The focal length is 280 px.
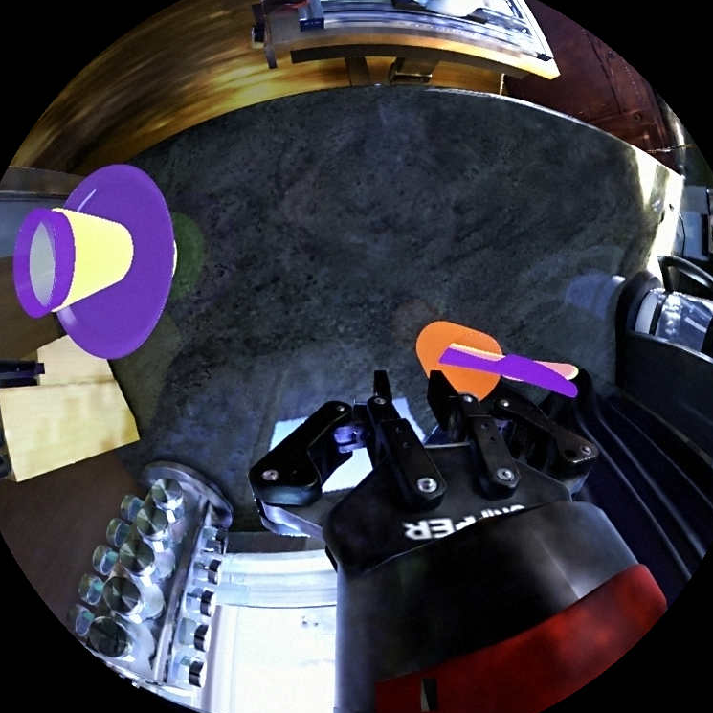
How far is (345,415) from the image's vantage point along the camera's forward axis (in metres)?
0.11

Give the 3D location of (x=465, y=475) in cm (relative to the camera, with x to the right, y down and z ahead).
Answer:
(3.6, 3.9, 8.0)

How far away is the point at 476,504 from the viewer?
0.220 ft

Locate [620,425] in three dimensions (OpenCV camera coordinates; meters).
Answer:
(0.546, 0.143, 0.368)

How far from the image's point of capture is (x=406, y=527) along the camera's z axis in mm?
62

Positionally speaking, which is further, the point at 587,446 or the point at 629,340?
the point at 629,340

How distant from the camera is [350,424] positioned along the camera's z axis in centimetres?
11.7

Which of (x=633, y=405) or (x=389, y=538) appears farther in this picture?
(x=633, y=405)

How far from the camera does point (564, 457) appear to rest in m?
0.08

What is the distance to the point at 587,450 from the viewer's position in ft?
0.25

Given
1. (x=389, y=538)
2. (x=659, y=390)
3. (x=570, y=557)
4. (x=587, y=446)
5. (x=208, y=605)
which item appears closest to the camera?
(x=570, y=557)

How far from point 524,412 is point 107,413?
0.44 m

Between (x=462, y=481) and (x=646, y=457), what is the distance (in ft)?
1.88

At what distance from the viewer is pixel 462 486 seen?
75 mm

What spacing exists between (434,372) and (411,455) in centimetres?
8.7

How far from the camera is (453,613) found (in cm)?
2.5

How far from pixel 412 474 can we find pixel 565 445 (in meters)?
0.07

